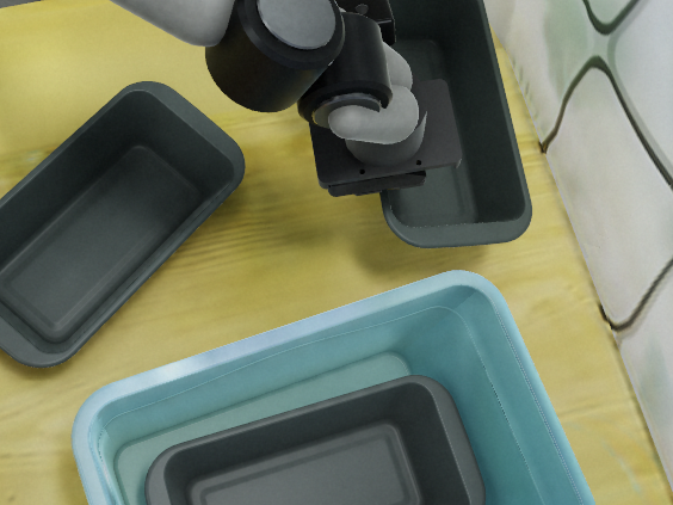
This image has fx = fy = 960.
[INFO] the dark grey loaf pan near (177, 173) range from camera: 0.86 m.
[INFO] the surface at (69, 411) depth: 0.77 m.
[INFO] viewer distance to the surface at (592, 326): 0.90 m.
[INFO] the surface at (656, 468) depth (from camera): 0.87 m.
